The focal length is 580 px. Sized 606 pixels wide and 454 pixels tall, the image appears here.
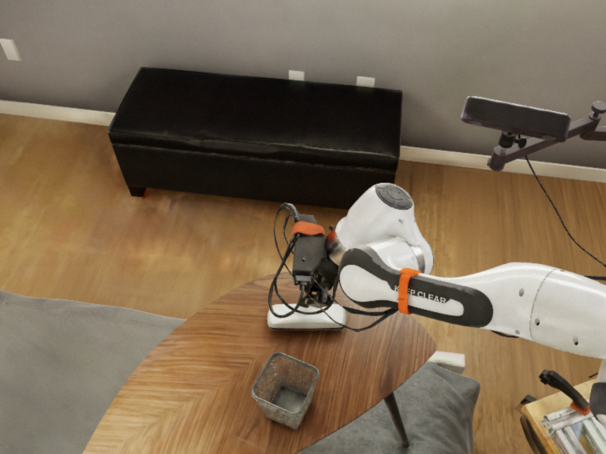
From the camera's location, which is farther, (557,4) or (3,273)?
(3,273)

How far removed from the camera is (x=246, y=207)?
272.1cm

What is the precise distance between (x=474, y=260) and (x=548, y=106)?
0.757 m

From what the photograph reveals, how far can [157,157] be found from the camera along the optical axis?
2.493 m

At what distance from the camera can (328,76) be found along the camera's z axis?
261.3 cm

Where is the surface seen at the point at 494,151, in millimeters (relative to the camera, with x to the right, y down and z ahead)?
(349, -138, 1062)

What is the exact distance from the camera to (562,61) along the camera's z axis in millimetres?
2385

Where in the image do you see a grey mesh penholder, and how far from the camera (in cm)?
[279, 408], 100.3 cm

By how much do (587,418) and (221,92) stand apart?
1.897 meters

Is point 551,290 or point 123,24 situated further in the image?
point 123,24

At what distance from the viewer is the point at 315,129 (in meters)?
2.395

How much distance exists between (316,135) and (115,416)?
1.511 metres

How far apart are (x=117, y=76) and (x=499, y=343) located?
6.891 feet

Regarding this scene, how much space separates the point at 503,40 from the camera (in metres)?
2.352

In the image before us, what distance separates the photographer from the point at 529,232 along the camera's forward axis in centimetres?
265.4

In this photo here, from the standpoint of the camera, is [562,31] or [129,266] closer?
[562,31]

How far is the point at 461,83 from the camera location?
2.541 m

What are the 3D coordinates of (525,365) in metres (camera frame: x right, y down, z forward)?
(0.858, 0.535, 2.247)
